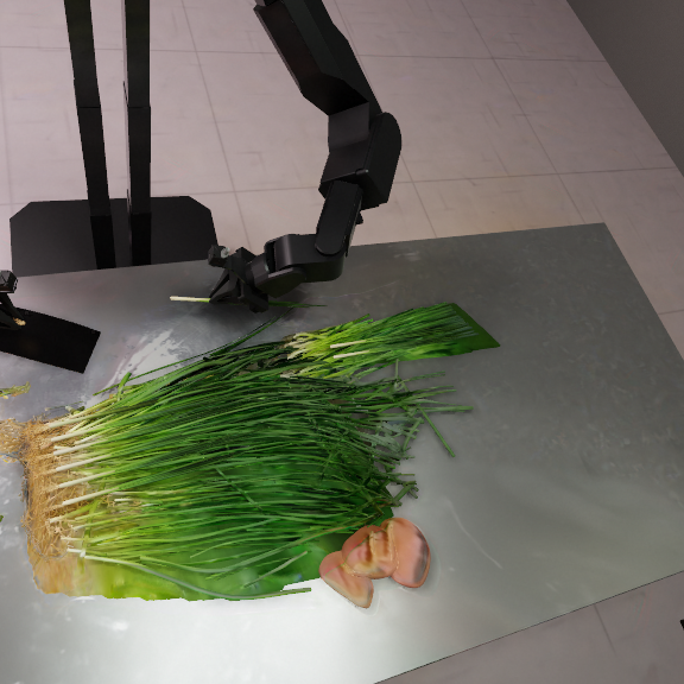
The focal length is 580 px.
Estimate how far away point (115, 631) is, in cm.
83.8
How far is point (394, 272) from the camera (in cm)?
125.7
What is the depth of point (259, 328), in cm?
111.7
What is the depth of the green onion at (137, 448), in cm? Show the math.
Actual size ≈ 22.0 cm
Endpoints: (55, 471), (207, 429)
Size in pixels = √((207 − 55)² + (471 − 429)²) = 158 px
Depth = focal length × actual size ÷ size in pixels = 580 × 22.0 ÷ 158 = 80.8 cm
